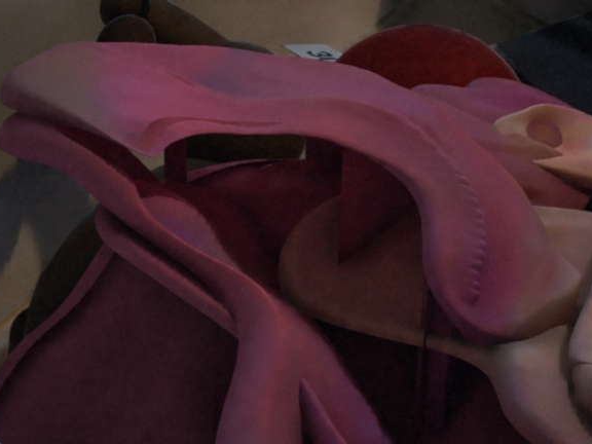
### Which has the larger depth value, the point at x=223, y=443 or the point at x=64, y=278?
point at x=64, y=278

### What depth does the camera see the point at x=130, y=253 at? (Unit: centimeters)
53.4

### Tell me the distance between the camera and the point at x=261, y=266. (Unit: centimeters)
57.8

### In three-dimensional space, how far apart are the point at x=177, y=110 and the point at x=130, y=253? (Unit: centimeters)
4.1

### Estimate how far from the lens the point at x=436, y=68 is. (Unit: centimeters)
69.1

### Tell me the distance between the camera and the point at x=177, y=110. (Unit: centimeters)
55.2

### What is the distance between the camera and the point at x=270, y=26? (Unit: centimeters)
76.3

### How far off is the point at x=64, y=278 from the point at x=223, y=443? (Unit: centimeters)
14.0

